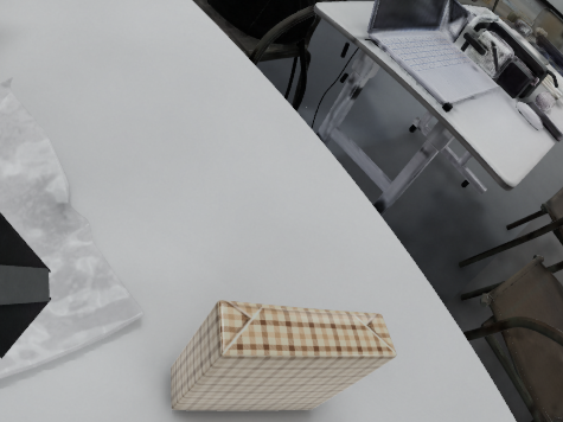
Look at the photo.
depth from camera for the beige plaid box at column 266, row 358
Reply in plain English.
8.3 inches from the camera.
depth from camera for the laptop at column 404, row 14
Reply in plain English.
40.3 inches from the camera.
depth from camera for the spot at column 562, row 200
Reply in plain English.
60.3 inches from the camera.
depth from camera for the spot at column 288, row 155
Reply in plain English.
18.3 inches from the camera.
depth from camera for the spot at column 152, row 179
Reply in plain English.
14.8 inches from the camera.
